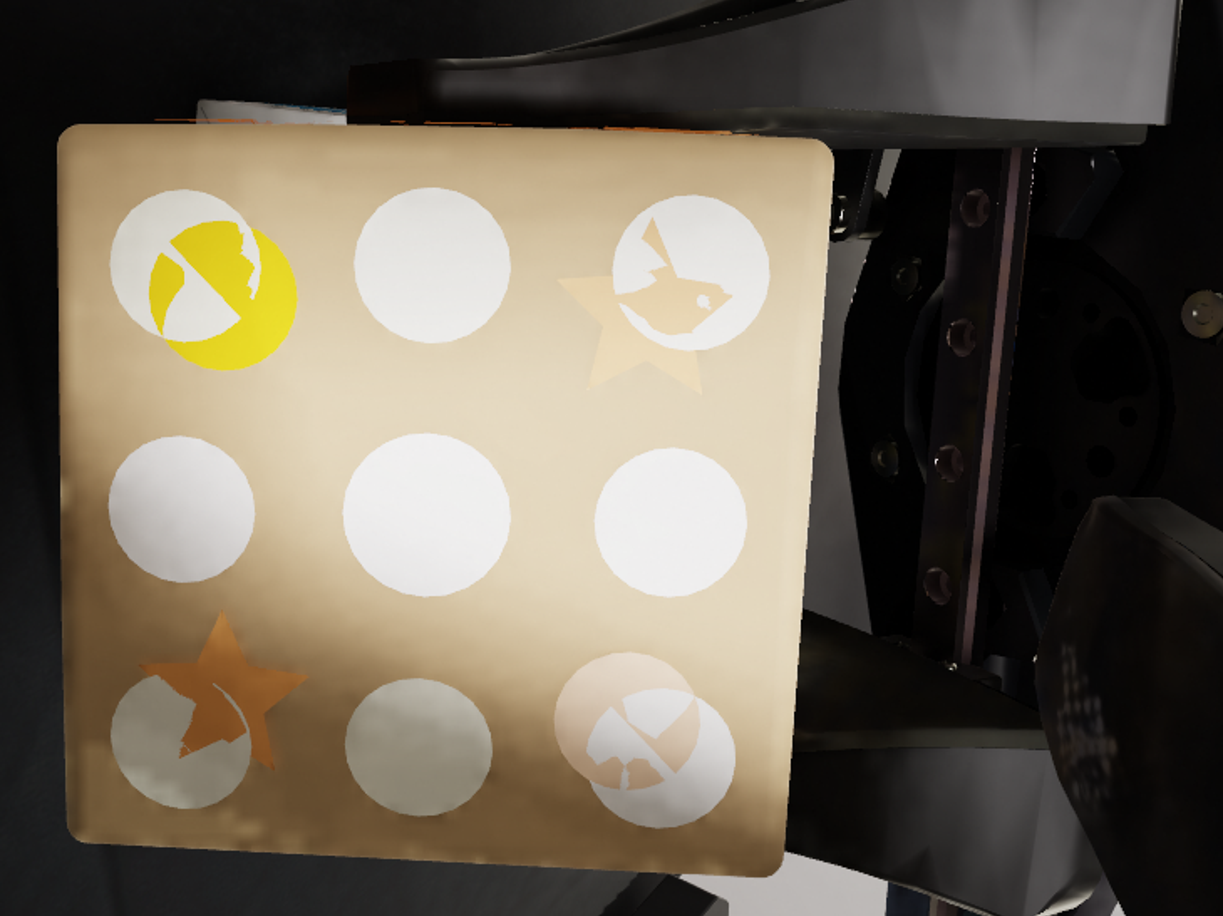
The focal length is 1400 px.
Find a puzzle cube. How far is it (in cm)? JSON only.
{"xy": [354, 416], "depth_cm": 10.2}
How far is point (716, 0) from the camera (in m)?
0.159
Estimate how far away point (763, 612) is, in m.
0.102
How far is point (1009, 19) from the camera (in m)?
0.129
